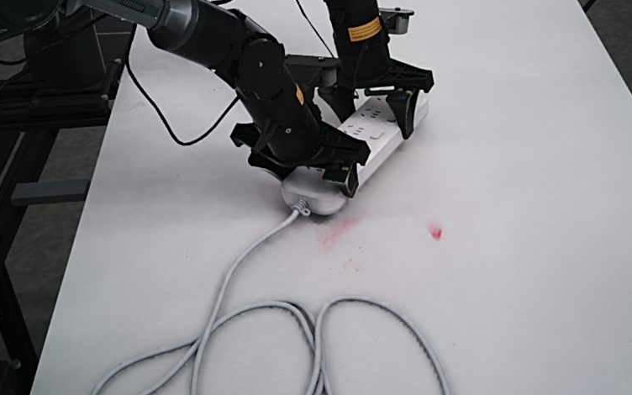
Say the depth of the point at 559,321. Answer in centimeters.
95.6 cm.

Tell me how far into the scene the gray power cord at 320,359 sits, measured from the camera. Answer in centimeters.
93.0 cm.

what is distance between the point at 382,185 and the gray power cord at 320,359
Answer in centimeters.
30.0 cm.

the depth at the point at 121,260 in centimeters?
109.9 cm.

